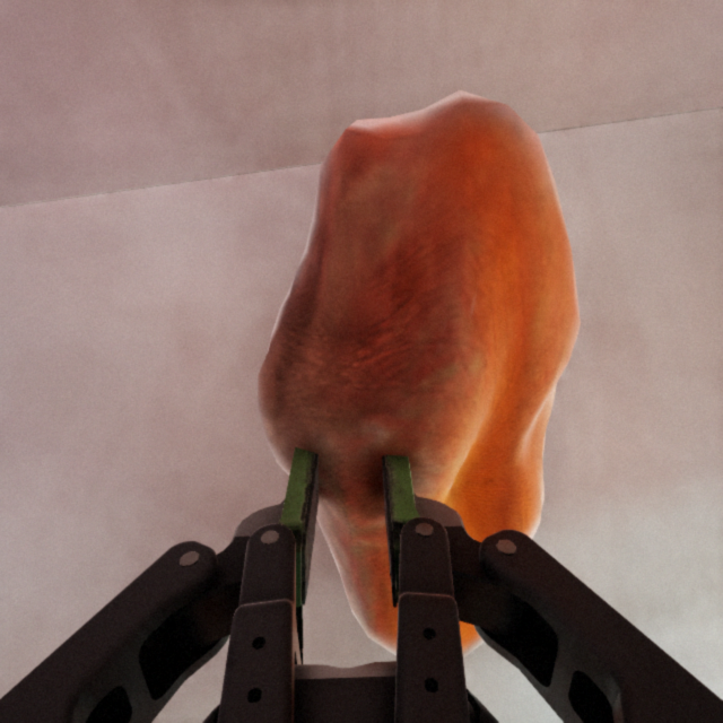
Would you say the surface at [298, 277] sits under 10 inches away from the camera?
Answer:
Yes.
For the surface at [381, 307] and the surface at [364, 711], whose distance to the camera is larger?
Answer:
The surface at [381, 307].
I want to know how far the surface at [364, 711] is from the surface at [521, 377]. [inches] No need to be exact. Write numbers in words.
Answer:
Five inches.
The surface at [461, 191] further away than the surface at [503, 635]?
Answer:
Yes.
I'm wondering how far the surface at [704, 714] is from the surface at [298, 277]. [inches] No need to be exact. Write numbers in words.
Answer:
Six inches.
Would the surface at [521, 377] be farther from the viewpoint than the surface at [704, 714]?
Answer:
Yes.
